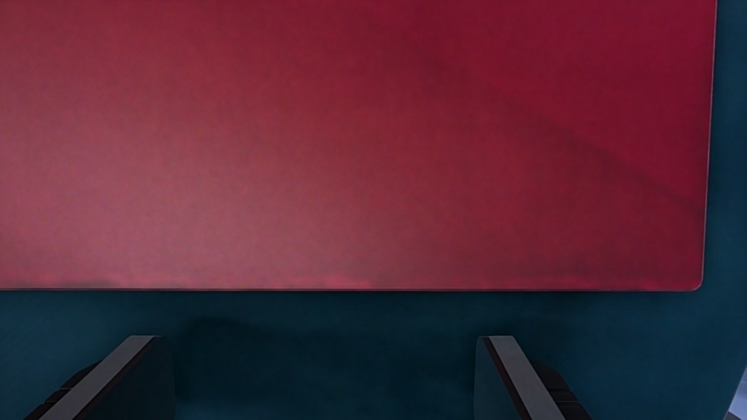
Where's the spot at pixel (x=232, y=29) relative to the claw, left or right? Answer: left
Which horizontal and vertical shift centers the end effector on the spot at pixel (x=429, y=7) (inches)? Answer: right 0.9 in, up 3.0 in
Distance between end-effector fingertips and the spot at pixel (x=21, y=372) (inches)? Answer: roughly 2.9 in
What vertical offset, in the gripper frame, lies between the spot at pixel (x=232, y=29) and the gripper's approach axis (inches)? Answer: up 2.9 in
